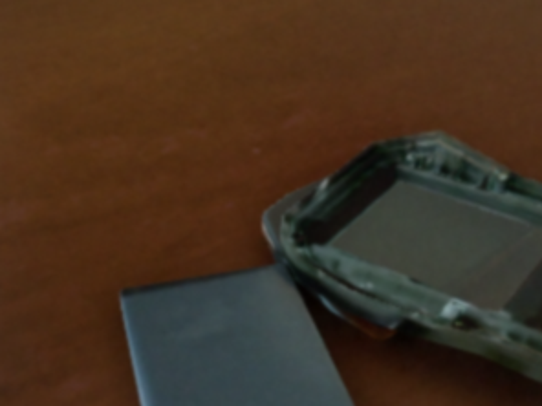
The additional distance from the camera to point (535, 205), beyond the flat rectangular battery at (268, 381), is 3.3 cm.
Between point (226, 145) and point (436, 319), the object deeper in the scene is point (226, 145).
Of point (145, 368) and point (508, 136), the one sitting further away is point (508, 136).
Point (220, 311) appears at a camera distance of 19.4 cm.
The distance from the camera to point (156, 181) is 24.0 cm.
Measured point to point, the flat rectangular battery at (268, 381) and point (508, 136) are 13.4 cm apart.
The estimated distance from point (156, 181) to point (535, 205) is 10.3 cm.
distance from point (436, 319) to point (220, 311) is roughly 4.9 cm
